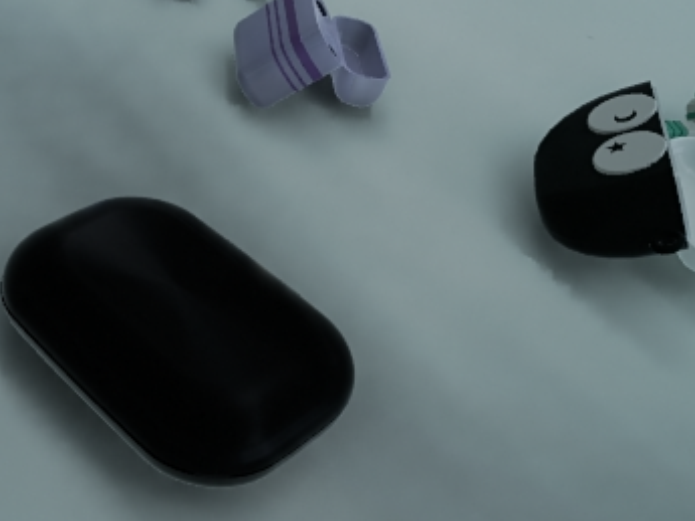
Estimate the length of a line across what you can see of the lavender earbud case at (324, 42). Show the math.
Real size ≈ 5.7 cm
Endpoints: (233, 44), (380, 41)
Size in pixels = √((380 − 233)² + (44 − 41)²) = 147 px
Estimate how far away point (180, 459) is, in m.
0.180
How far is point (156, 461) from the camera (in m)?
0.184
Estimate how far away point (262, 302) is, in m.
0.203
